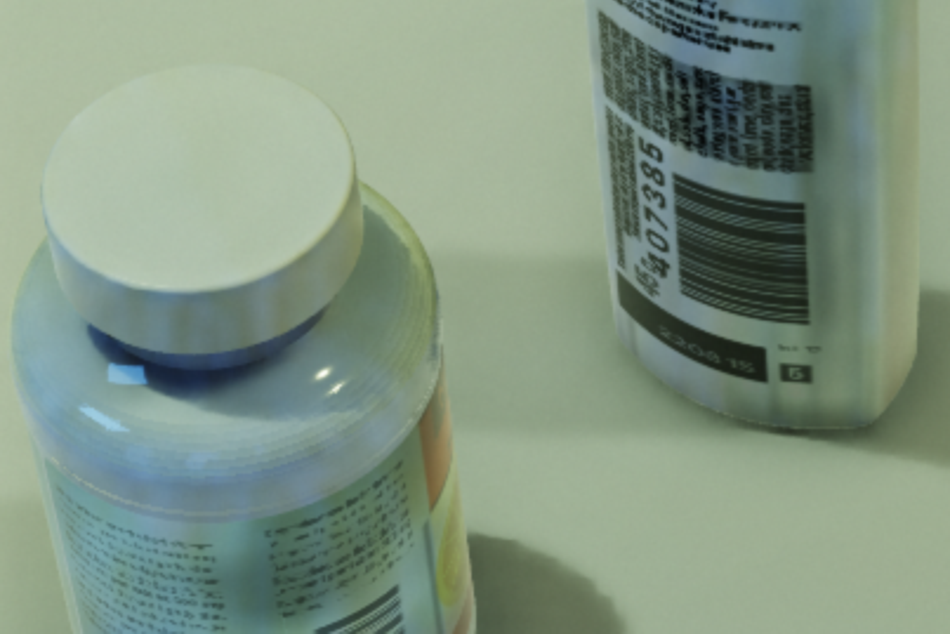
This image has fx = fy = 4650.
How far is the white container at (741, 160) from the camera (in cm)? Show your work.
Actual span ≈ 4.6 cm
Edges: (596, 160), (918, 160)
Span in the image = 918 - 596 = 322 px
Distance from the camera = focal length · actual span / span in the image = 4650 · 4.6 / 322 = 66.4 cm
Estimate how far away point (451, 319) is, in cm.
68.9
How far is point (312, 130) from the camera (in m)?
0.58
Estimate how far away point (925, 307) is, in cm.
68.5
